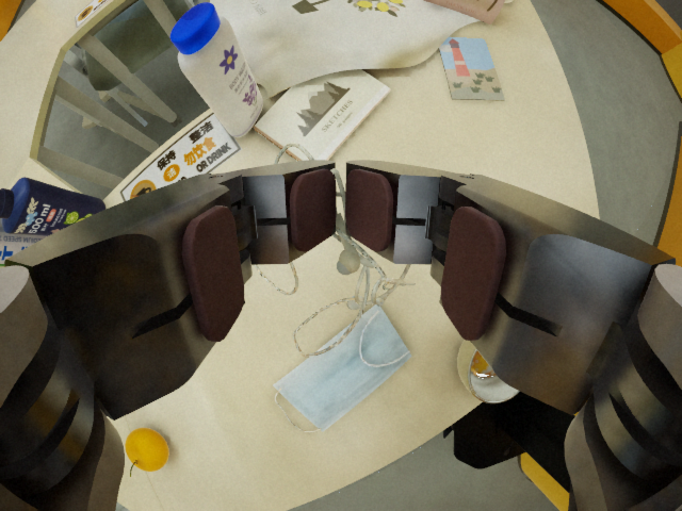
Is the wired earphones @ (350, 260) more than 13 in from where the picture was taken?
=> no
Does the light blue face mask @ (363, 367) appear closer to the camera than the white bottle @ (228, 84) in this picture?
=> no
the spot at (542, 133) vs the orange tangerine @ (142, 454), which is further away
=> The farther one is the spot at (542, 133).
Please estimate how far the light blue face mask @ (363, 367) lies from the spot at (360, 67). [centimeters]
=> That's roughly 41.3 cm.
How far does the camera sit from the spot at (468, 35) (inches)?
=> 15.6 in.
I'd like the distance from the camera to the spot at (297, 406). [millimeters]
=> 375 mm.
